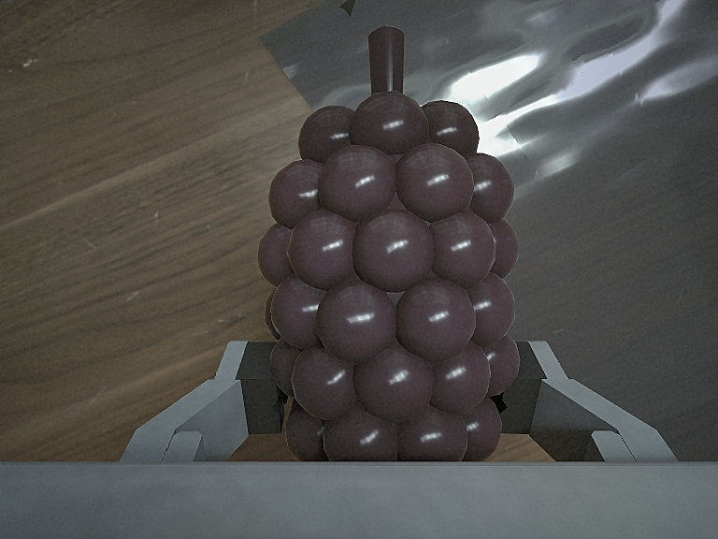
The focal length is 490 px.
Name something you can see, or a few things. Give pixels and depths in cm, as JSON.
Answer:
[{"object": "toy grapes", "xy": [378, 225], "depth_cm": 9.3}]

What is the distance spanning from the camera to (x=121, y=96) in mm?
261

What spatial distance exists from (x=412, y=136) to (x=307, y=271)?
0.117 ft

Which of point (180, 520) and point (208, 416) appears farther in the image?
point (208, 416)

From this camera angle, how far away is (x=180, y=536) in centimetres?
6.9

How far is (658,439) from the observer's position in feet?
0.313

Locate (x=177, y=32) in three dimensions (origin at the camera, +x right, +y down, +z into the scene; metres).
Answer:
(-0.096, -0.125, 0.258)

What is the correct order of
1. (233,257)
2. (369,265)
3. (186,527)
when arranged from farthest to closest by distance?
(233,257) → (369,265) → (186,527)

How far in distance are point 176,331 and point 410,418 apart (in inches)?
7.99

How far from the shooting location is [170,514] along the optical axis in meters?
0.072

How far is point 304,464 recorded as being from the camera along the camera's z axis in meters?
0.082

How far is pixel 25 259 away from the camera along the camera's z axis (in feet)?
0.882

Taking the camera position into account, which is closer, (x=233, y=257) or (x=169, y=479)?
(x=169, y=479)

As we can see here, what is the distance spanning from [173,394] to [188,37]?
0.632ft

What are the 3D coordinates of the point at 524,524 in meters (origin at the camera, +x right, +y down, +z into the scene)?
(0.024, 0.037, 0.071)

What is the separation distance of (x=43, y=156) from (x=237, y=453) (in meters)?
0.194

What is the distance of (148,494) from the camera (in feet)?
0.247

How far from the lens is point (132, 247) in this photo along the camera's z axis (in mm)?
267
